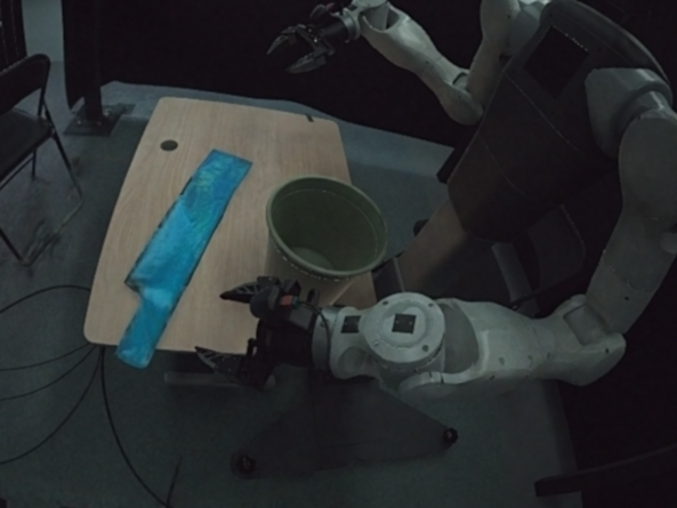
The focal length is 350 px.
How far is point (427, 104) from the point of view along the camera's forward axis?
188.6cm

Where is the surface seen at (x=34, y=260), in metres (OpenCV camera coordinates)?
(-1.225, 0.021, 1.026)

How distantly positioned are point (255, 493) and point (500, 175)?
1.111 meters

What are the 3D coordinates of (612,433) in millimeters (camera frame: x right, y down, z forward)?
(1190, 765, 1030)

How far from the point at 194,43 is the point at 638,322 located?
244.3 cm

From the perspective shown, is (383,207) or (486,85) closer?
(486,85)

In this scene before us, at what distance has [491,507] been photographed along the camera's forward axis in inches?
43.00

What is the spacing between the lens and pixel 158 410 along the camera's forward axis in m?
0.954

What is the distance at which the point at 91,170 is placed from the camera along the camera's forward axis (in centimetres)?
137.0

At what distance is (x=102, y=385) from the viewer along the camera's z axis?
0.912 m

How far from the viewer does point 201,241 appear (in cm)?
69.3

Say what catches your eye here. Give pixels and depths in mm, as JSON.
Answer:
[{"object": "flat blue sheet", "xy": [183, 235], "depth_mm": 683}]

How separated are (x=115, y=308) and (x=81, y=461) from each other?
717 mm

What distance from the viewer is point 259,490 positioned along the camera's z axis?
920mm

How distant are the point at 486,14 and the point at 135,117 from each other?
1904 millimetres

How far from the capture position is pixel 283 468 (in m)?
0.945

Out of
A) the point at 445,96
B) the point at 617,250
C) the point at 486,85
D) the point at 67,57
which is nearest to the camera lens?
the point at 617,250

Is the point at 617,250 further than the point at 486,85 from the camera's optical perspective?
No
